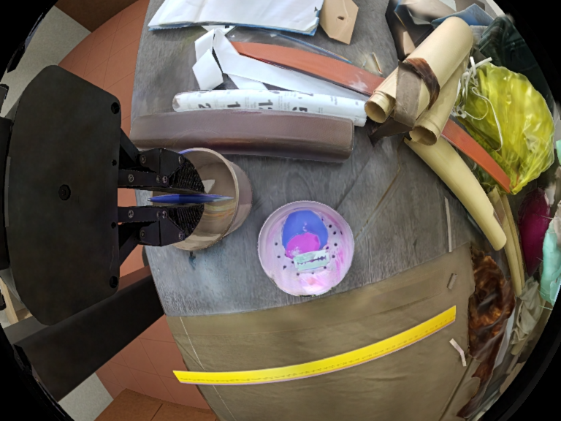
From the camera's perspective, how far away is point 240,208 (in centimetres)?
20.3

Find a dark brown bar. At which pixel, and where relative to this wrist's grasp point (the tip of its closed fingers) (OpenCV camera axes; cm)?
[265,129], offset (6.6, -7.4, 2.7)

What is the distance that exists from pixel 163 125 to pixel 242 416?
536mm

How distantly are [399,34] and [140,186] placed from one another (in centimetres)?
37.6

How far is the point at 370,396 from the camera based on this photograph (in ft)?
0.867

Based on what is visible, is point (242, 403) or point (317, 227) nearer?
point (317, 227)

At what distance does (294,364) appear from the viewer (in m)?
0.270

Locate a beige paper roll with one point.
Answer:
(442, 164)

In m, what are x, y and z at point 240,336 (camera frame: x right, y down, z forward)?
(-0.058, 0.185, 0.273)

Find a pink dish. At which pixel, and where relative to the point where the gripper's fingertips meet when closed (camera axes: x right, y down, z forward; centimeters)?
[275,261], offset (7.6, 7.2, 6.6)

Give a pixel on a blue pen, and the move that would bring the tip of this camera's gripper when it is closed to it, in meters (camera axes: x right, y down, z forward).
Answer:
(176, 199), offset (-0.014, 0.001, -0.006)

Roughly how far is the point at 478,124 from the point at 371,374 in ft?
1.422

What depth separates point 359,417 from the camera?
0.269m

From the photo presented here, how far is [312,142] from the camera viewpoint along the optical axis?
214 millimetres

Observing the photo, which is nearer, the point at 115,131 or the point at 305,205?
the point at 115,131

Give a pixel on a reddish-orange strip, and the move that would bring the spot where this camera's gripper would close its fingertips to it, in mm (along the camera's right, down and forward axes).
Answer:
[361, 79], offset (185, -156, 36)

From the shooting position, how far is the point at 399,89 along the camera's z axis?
0.170 meters

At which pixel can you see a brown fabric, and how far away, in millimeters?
(436, 392), 253 millimeters

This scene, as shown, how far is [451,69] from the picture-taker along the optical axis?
0.525ft

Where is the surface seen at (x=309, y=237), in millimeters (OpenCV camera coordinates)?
(35, 32, 253)

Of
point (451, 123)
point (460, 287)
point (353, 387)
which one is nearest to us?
point (451, 123)

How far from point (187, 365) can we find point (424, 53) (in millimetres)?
585

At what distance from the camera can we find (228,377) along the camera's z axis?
0.277 m
